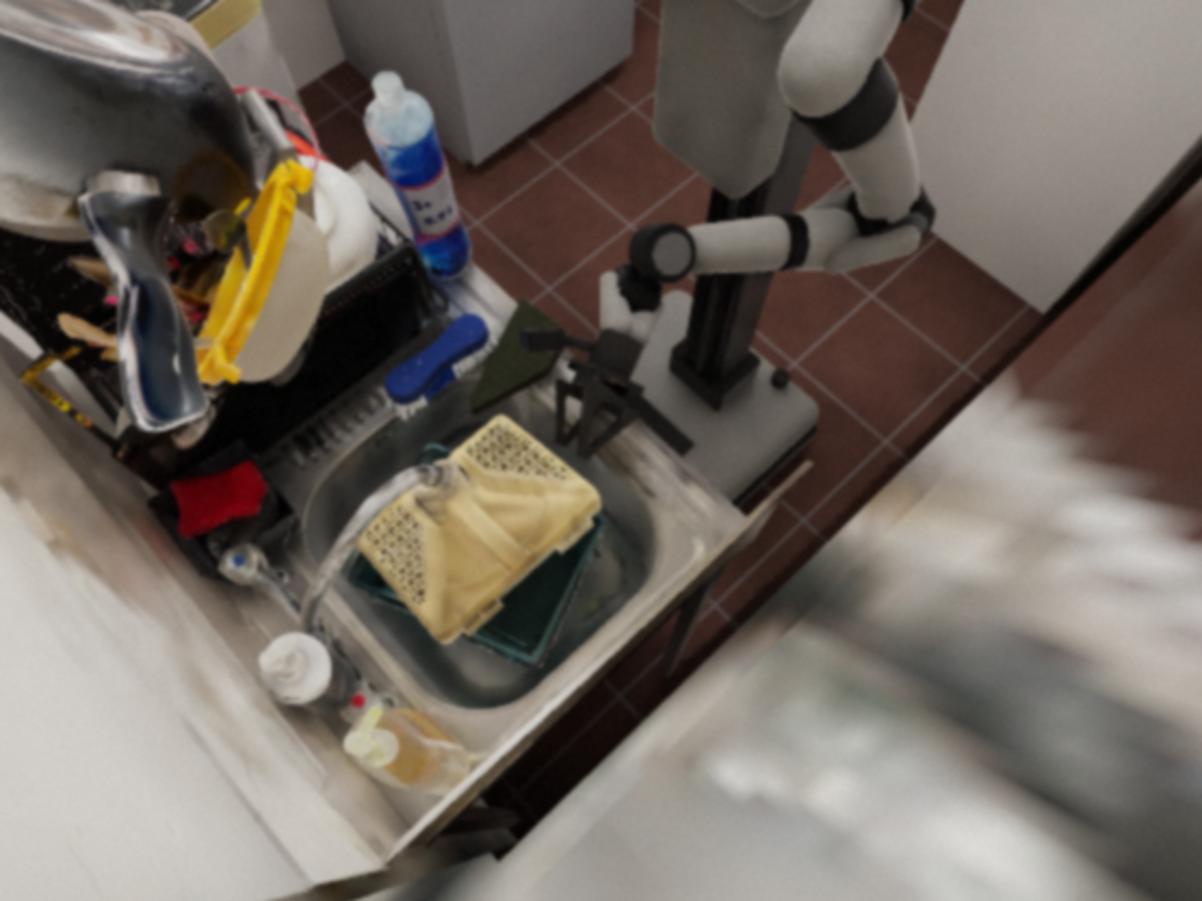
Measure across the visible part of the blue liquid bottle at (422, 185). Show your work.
Actual size: about 6.6 cm
Edge pixels: (396, 193), (450, 177)
Size in pixels = sqrt((450 - 396)^2 + (193 - 177)^2) = 56 px
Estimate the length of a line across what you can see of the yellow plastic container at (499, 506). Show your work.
Actual size: about 24.6 cm
Edge pixels: (398, 597), (556, 456)
Size in pixels = sqrt((556 - 398)^2 + (597 - 456)^2) = 212 px
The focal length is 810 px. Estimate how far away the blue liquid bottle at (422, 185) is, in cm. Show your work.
Depth = focal length * actual size / size in pixels = 810 * 6.6 / 56 = 95.5 cm
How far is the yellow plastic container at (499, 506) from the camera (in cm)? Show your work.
Depth = focal length * actual size / size in pixels = 810 * 24.6 / 212 = 94.0 cm
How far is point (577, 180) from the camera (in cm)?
226.9
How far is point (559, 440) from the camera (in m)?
0.990
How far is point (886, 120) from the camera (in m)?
0.772
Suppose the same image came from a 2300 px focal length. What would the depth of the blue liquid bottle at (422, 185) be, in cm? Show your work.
Depth = focal length * actual size / size in pixels = 2300 * 6.6 / 56 = 271.1 cm
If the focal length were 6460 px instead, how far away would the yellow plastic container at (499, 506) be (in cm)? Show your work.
Depth = focal length * actual size / size in pixels = 6460 * 24.6 / 212 = 749.6 cm
